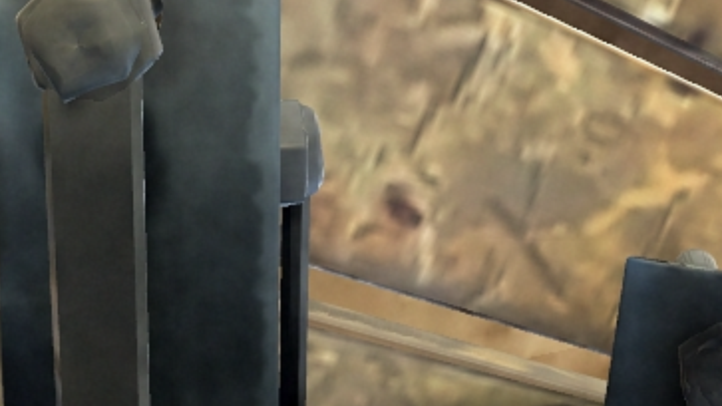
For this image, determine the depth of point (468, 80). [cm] 22.7
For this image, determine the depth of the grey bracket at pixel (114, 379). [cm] 14.3
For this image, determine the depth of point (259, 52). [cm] 14.8
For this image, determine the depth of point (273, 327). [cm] 16.0
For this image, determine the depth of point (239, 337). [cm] 16.0
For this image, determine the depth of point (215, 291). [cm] 15.7
